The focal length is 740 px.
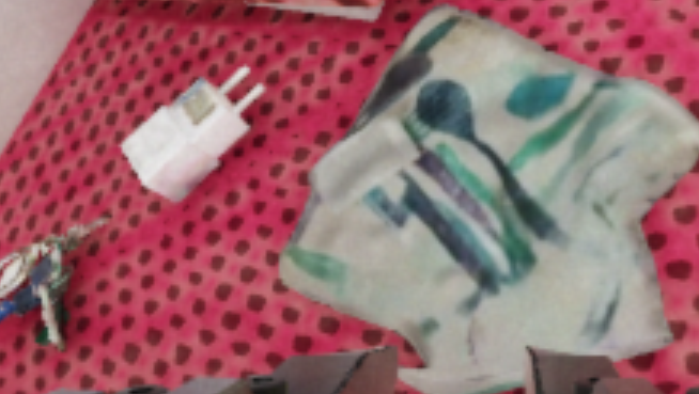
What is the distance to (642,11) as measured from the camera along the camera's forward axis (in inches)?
11.30

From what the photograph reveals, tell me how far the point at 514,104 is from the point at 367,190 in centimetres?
7.1

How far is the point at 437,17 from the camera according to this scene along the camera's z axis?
1.105 ft

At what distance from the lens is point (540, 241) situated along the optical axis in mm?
264

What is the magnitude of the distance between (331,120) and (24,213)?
0.620 feet

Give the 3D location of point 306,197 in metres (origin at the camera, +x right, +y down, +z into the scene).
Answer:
(-0.017, 0.000, 0.341)

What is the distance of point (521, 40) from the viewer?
30.7 centimetres

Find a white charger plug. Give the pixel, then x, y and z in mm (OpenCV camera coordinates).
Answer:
[177, 168], at (-75, -14, 366)

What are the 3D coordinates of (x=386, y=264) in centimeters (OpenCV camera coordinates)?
(1.6, 2.6, 29.3)

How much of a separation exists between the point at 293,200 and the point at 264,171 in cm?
2.6

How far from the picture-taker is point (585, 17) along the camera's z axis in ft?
0.987

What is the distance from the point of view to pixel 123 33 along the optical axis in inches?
18.41

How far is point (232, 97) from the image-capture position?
1.295ft

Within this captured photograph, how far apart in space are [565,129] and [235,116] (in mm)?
160

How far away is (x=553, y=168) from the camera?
0.272m
